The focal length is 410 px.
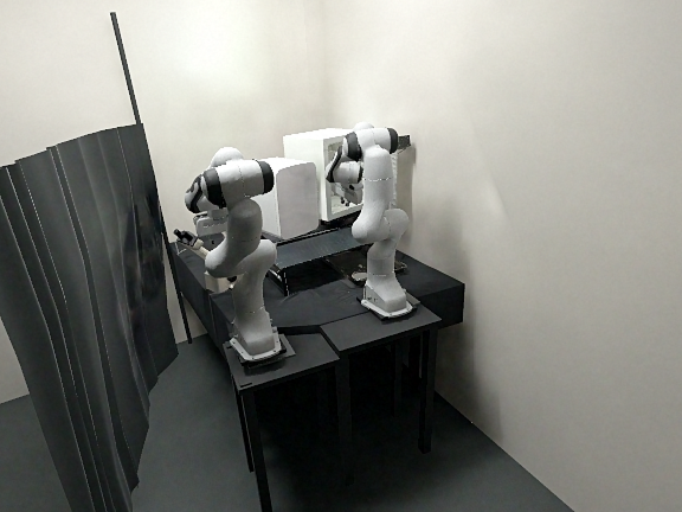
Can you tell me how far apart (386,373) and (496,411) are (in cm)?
68.2

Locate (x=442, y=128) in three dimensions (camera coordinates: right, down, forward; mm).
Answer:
(431, -552, 1804)

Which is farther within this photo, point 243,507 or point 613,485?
point 243,507

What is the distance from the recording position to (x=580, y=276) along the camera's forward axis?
143.2 cm

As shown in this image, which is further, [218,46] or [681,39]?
[218,46]

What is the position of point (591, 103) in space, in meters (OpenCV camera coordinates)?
(0.733, -0.450, 1.273)

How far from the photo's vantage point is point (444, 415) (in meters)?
2.151

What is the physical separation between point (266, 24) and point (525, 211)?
1.928 meters

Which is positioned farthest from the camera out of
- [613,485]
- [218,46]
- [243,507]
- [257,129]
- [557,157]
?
[257,129]

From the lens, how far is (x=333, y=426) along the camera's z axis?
82.28 inches

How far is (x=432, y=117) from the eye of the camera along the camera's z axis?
72.31 inches

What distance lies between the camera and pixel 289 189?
198.8cm

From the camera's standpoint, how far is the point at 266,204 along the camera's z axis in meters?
2.029

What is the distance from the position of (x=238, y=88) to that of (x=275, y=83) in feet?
0.839

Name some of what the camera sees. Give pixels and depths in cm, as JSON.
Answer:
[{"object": "microscope", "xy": [191, 241], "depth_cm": 172.4}, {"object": "black low rack", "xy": [285, 256], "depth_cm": 191.3}]

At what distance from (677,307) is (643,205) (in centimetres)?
29.5

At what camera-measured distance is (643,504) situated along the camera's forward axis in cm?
143.8

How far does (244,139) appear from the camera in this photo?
2.612m
